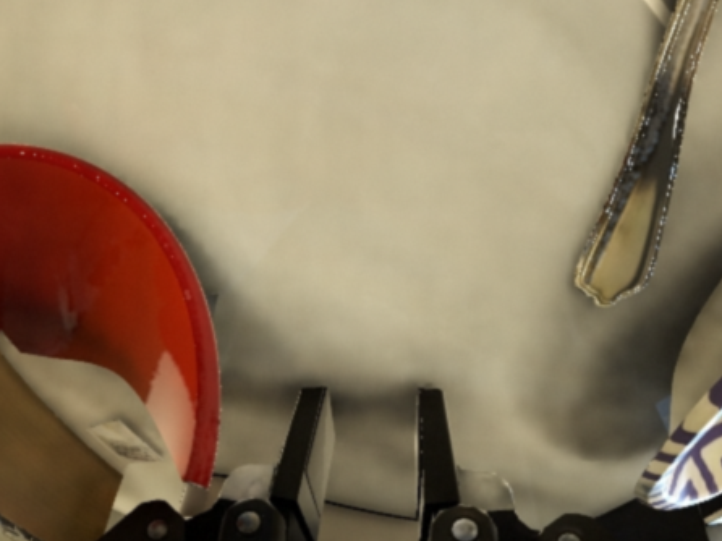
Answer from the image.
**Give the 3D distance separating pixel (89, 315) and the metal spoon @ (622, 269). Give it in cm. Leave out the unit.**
13.0

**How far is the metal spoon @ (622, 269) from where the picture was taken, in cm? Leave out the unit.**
6.7

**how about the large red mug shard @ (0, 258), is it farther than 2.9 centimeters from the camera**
Yes.

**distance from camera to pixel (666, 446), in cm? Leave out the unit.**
5.2

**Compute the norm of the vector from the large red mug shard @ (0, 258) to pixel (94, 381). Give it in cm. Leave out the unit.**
6.7

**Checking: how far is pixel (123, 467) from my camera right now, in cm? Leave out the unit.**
16.1

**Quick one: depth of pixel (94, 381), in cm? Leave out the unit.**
11.1

